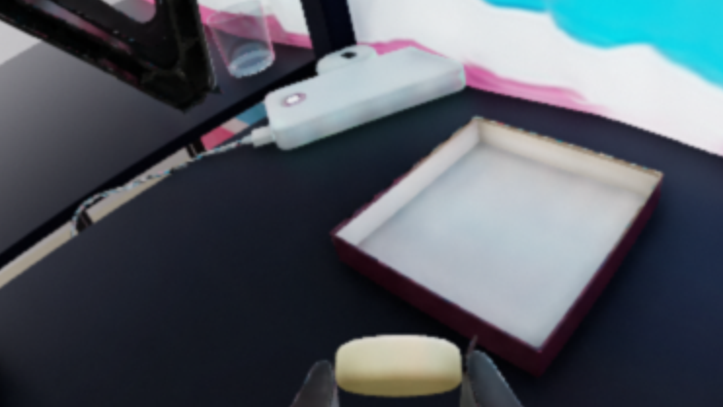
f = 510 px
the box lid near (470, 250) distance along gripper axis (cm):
13.1
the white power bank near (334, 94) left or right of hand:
left
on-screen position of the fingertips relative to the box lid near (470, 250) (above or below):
below
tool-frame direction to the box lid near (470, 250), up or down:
down
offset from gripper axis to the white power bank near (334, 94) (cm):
4.5 left / 5.3 down
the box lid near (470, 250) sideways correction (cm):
3.7 right
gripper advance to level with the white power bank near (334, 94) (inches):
11.6
